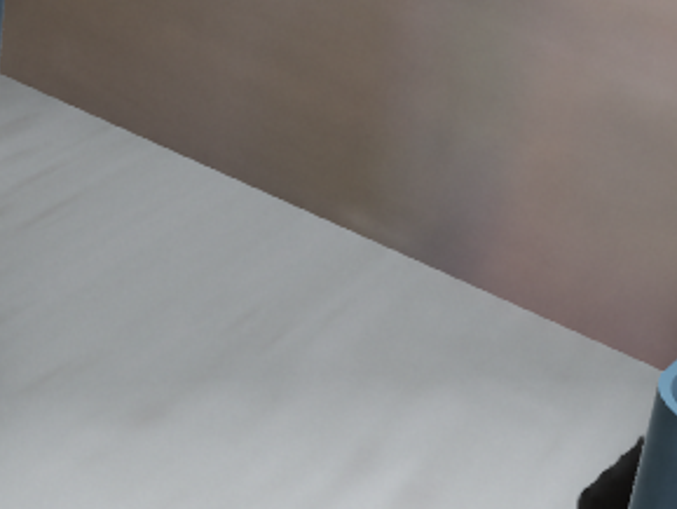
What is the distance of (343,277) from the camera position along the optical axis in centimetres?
31.5

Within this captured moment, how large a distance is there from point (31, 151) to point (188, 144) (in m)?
0.040

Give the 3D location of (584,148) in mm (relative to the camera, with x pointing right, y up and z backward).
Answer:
(52, 22, -293)

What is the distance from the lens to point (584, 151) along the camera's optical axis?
0.962 feet

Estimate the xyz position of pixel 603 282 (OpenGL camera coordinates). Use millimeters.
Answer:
(57, -6, -303)

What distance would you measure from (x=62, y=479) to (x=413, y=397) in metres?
0.075

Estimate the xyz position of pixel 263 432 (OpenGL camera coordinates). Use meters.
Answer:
(-0.014, -0.034, -0.263)

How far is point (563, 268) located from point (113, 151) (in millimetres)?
119

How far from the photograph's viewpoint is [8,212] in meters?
0.316

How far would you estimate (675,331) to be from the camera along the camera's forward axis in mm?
298

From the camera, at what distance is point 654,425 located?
0.231m

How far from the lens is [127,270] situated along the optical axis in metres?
0.303

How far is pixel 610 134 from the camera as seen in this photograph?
0.289 meters

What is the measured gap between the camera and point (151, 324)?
28.7 centimetres

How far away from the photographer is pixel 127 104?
357mm
